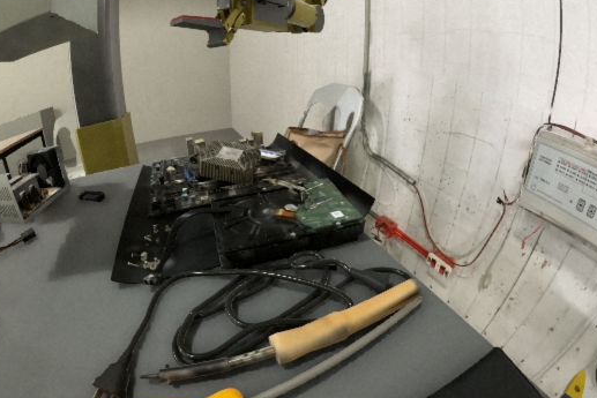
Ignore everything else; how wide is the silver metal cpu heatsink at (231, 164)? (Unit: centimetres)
8.3
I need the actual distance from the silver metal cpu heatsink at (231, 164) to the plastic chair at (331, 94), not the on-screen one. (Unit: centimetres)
104.0
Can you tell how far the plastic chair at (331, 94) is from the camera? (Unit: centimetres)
124.2
